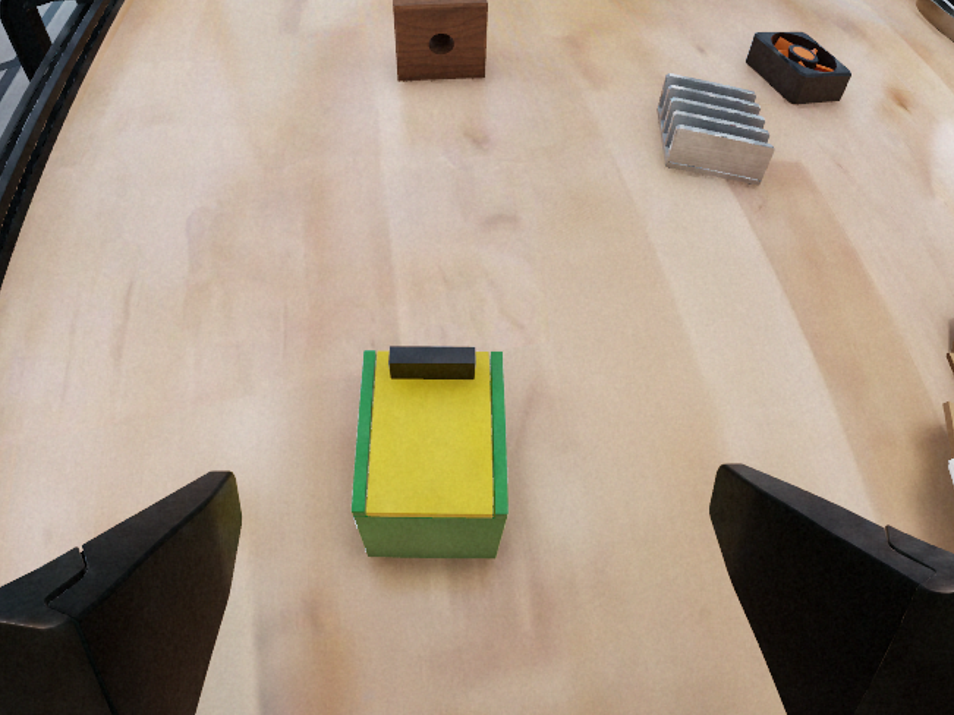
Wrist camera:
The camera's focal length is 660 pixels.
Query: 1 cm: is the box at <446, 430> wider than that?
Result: yes
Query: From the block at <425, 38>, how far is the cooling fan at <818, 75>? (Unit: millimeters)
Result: approximately 194 mm
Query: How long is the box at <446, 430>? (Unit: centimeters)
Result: approximately 5.4 cm
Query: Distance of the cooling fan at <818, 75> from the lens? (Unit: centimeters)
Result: approximately 25.4 cm
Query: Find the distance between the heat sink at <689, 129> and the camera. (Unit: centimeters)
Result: approximately 22.3 cm
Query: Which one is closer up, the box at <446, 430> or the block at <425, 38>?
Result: the box
